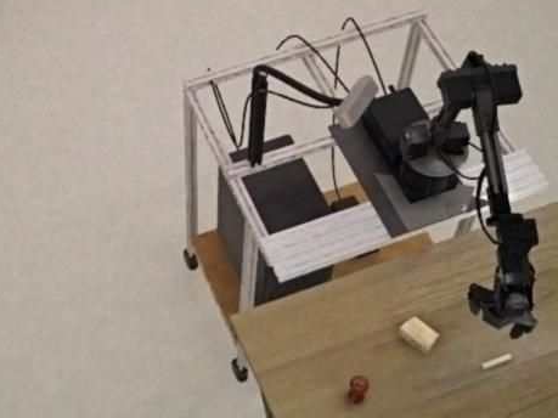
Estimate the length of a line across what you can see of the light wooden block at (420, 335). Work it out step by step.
True size ≈ 5.3 cm
Edges: (403, 323), (432, 345)
Size in the image = sqrt((432 - 403)^2 + (345 - 323)^2) = 36 px
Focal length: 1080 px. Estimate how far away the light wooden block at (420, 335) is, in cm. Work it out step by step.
Depth = focal length * true size / size in the image = 1080 * 5.3 / 36 = 159.0 cm
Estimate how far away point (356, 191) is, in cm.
248.1
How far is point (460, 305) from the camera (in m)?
1.701
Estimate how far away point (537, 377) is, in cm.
162.7
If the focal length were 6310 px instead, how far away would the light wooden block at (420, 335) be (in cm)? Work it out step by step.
Depth = focal length * true size / size in the image = 6310 * 5.3 / 36 = 929.0 cm
